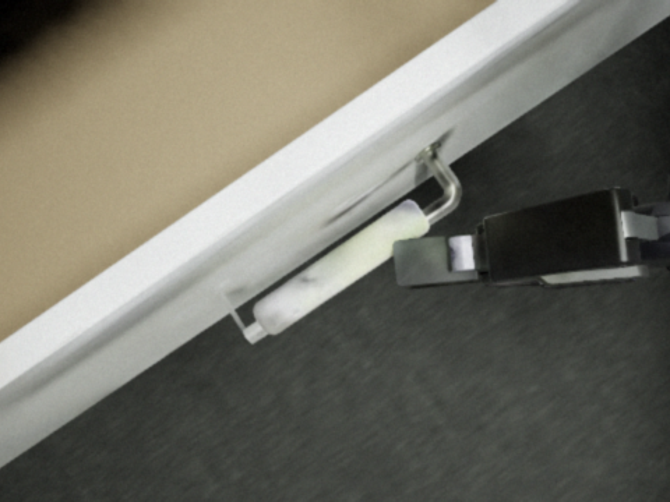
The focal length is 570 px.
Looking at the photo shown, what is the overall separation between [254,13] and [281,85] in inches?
2.03

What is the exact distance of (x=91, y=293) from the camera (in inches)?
9.57

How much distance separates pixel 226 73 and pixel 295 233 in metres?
0.131

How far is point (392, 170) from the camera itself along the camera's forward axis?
29.3 centimetres

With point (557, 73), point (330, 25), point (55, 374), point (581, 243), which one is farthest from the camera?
point (330, 25)

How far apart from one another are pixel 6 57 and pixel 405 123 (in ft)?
0.976

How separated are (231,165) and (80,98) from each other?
0.370ft

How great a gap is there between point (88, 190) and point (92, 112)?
2.00 inches

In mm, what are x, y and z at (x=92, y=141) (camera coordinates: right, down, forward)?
(-153, -69, 371)

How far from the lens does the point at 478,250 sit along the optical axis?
24.5 cm

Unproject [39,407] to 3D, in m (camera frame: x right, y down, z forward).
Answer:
(-0.153, 0.082, 0.307)

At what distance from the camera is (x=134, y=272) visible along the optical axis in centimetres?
24.1

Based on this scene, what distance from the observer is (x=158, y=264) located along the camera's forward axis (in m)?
0.239

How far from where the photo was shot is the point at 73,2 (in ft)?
1.268

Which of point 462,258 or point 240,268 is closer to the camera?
point 462,258

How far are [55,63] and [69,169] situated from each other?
0.073m

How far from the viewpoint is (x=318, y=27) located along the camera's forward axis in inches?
13.90

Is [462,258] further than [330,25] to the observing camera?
No

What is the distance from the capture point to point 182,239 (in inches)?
9.40

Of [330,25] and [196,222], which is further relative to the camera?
[330,25]

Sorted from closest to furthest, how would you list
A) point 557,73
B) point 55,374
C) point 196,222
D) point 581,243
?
point 581,243, point 196,222, point 55,374, point 557,73

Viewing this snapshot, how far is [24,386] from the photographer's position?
262mm

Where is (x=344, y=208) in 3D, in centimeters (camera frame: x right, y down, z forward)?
(0.5, -2.2, 30.3)
